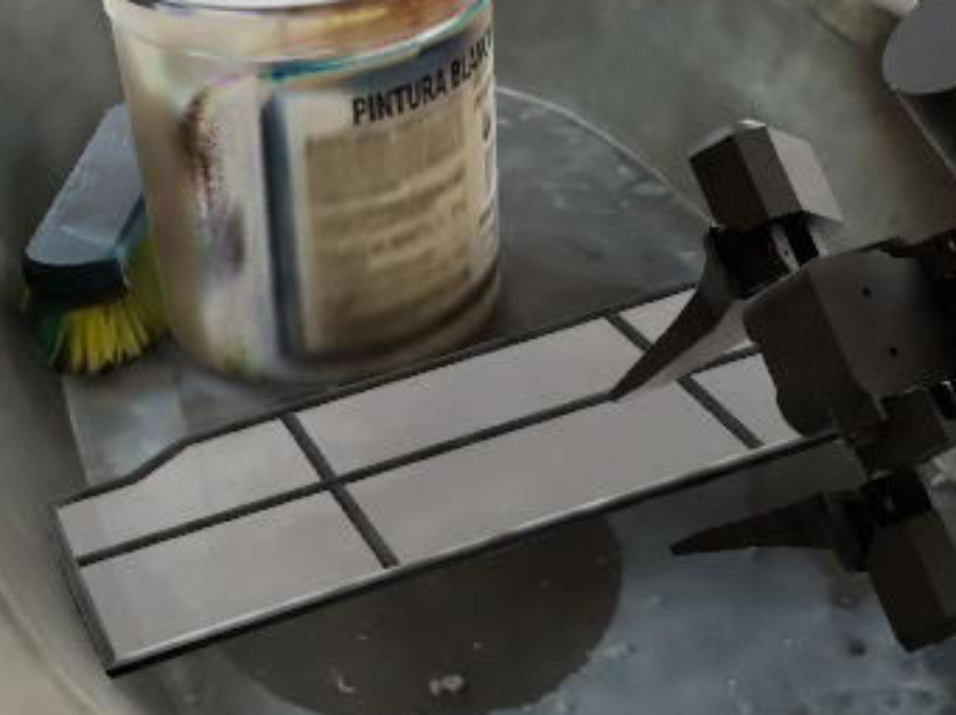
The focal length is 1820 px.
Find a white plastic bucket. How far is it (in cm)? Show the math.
Pixel: (329, 222)
Edge pixels: (129, 119), (495, 119)
Apparent size = 495 - 129 = 366 px
True size ≈ 16.1 cm
Depth = focal length · true size / apparent size = 1820 · 16.1 / 366 = 80.1 cm
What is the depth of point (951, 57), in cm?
53.4
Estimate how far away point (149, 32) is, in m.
0.751
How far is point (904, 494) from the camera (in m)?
0.610
